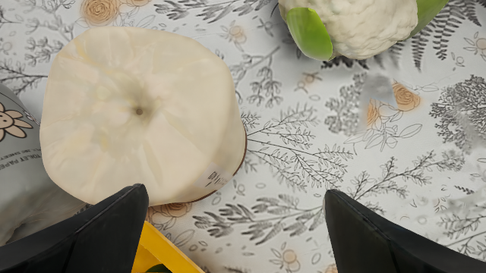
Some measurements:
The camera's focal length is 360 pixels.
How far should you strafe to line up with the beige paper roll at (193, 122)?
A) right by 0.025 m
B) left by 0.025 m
B

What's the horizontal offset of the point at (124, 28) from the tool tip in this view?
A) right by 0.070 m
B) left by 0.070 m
B

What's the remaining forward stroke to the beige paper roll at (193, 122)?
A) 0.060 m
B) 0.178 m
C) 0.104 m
A

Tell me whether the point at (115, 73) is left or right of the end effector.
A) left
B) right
A

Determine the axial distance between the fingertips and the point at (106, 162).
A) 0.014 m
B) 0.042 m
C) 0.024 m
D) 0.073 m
B

